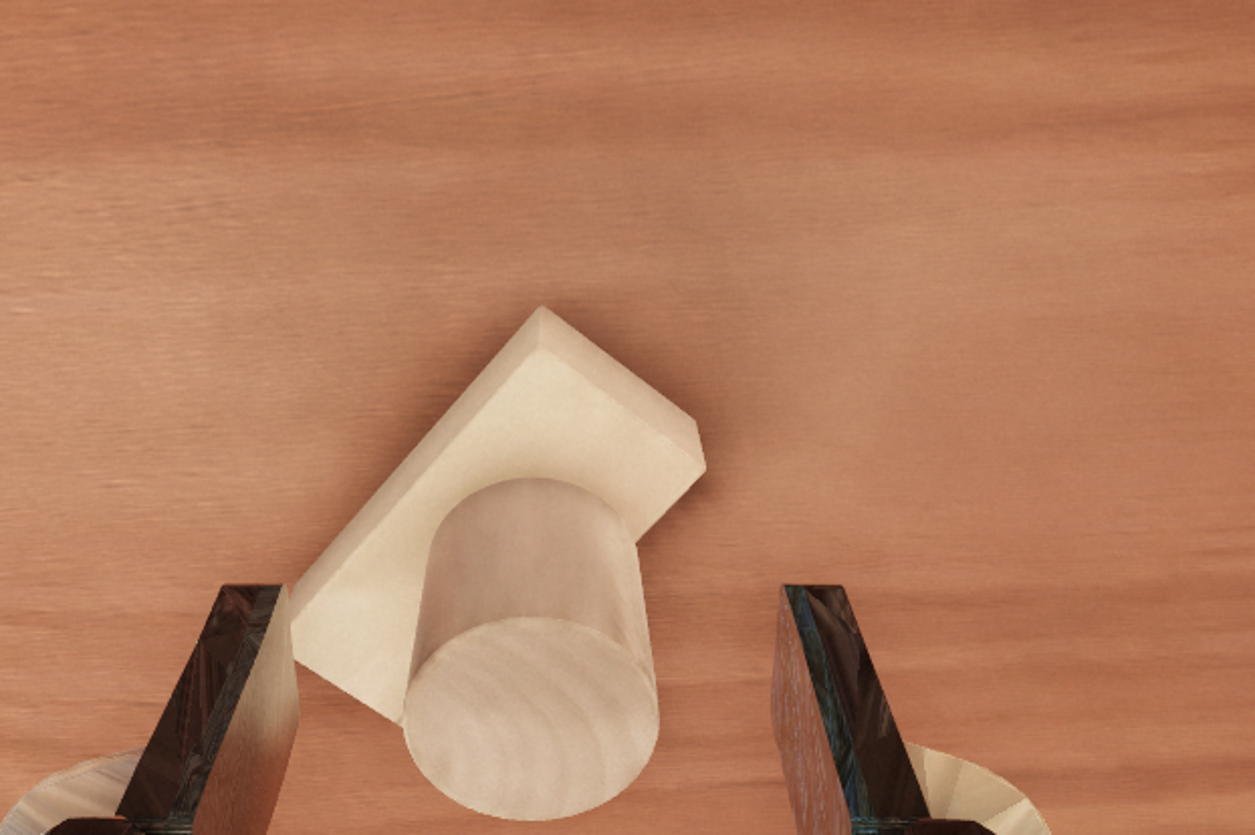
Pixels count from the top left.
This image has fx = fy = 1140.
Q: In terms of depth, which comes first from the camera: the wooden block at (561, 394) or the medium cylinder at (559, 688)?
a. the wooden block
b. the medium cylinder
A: b
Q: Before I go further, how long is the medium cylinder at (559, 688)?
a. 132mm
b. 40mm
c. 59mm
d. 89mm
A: b
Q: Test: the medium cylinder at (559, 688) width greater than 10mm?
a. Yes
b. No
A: a
